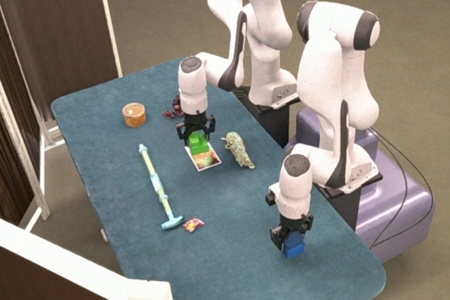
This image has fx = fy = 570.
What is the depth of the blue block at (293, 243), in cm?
168.4
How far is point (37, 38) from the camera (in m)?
2.964
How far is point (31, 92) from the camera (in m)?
3.104
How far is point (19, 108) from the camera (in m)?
2.726
